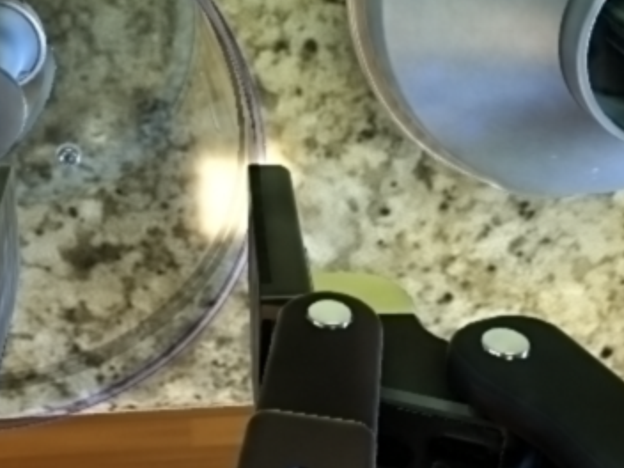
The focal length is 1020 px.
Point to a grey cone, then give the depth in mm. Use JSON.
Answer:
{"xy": [580, 16], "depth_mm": 232}

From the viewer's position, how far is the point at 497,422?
109 mm

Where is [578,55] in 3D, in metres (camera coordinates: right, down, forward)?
(0.059, -0.040, 0.234)

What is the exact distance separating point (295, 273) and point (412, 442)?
0.03 meters

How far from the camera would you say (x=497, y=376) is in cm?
10.8

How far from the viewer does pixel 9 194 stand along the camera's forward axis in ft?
0.48

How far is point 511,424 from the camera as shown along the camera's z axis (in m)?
0.11

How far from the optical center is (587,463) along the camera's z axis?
10.0 cm

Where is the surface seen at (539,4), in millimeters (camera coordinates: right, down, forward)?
(52, -54, 243)

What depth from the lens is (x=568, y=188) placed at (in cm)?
30.1

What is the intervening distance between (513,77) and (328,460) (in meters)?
0.18

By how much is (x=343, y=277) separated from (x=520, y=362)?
3.0cm

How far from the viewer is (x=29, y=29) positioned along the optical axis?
27.1cm

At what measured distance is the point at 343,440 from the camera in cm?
9.3

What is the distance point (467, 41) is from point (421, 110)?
2.9 cm
